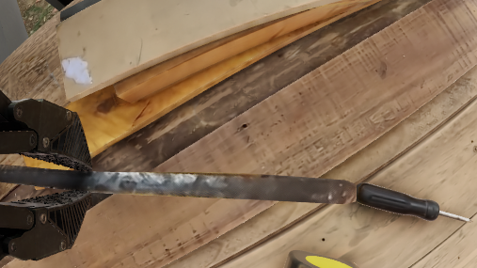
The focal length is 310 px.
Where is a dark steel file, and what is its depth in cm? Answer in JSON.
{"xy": [183, 184], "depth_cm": 17.7}
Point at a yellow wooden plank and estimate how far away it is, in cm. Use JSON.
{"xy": [106, 120], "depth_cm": 28.1}
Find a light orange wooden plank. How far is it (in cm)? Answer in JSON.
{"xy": [216, 53], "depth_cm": 24.1}
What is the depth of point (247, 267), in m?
0.266
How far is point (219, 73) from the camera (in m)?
0.262
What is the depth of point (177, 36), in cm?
22.5
